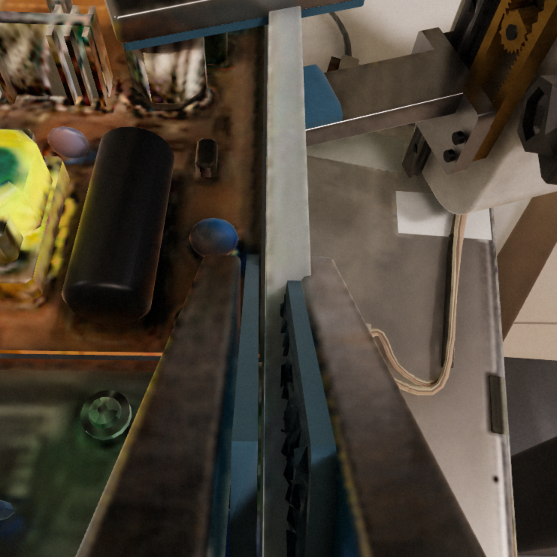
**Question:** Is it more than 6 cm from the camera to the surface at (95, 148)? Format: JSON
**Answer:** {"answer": true}

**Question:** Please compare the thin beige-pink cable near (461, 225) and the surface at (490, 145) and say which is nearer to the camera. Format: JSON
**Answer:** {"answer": "surface at (490, 145)"}

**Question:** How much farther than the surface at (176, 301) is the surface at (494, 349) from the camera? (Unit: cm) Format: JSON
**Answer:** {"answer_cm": 9.5}

